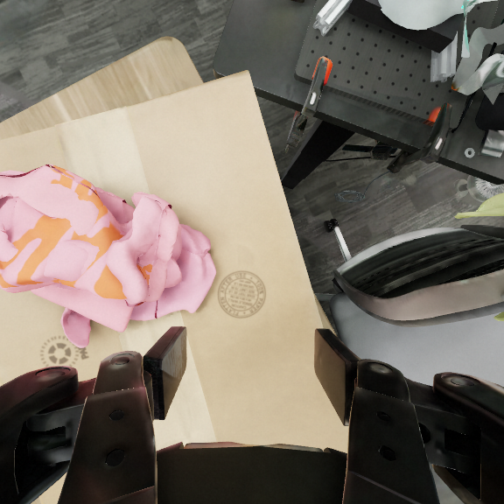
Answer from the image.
Does the hand's line of travel pass the pink shirt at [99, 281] at a distance of 2 inches or less? Answer yes or no.
no
Measure how far the surface at [18, 199] is from the gripper's fingertips. (in inches)
8.4 inches
Alignment to the surface at [50, 290], two components please: lateral and vertical. (in inches)
left 7.4 inches; up 0.3 inches
left or right for the surface at [60, 342]
left
